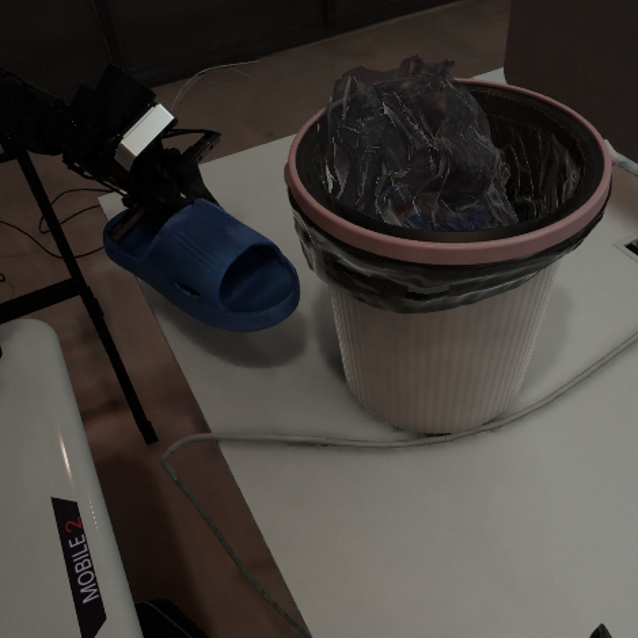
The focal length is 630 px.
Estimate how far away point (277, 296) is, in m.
0.62
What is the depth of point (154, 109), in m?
0.61
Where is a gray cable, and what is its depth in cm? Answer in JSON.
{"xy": [246, 436], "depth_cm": 61.4}
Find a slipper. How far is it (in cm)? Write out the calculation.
Location: (216, 266)
Edge pixels: (175, 305), (234, 217)
Size in the image = sqrt((234 - 175)**2 + (305 - 217)**2) = 106 px
Real size ~ 10.7 cm
Depth = focal length * real size / size in the image = 630 * 10.7 / 106 = 63.6 cm
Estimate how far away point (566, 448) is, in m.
0.60
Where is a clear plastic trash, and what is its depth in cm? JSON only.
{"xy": [454, 171], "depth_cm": 41.8}
